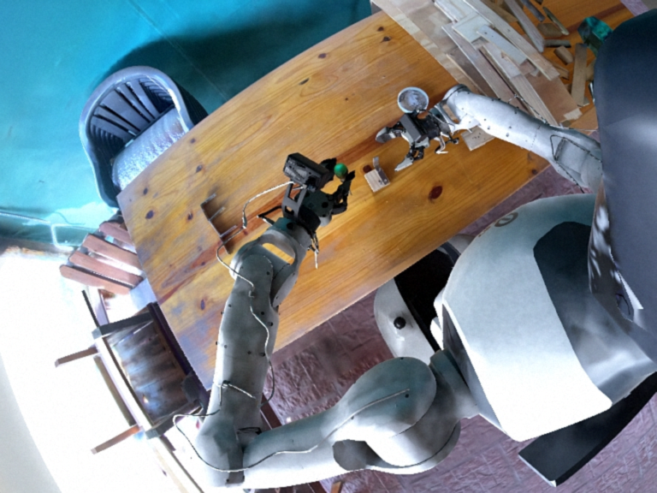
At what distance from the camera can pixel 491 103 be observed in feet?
2.095

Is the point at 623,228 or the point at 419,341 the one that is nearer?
the point at 623,228

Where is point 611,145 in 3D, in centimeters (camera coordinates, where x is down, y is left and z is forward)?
(-4.4, -12.2, 9.8)

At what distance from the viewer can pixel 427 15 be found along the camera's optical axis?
2.859 feet

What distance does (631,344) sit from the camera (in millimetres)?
158

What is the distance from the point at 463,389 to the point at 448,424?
0.160 ft

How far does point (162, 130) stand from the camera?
1.078 meters

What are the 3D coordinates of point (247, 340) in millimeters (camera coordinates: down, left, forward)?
(137, 118, 452)

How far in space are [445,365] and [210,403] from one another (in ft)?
1.150

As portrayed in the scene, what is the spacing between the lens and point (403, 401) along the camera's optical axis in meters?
0.298

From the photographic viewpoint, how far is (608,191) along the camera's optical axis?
0.367 feet

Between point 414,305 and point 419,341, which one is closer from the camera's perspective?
point 419,341

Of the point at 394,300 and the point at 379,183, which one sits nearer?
the point at 379,183

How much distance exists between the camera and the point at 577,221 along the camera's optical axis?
281 mm

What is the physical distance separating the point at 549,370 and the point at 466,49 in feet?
3.173

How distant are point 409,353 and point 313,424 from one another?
0.932 metres

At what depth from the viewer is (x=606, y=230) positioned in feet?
0.440
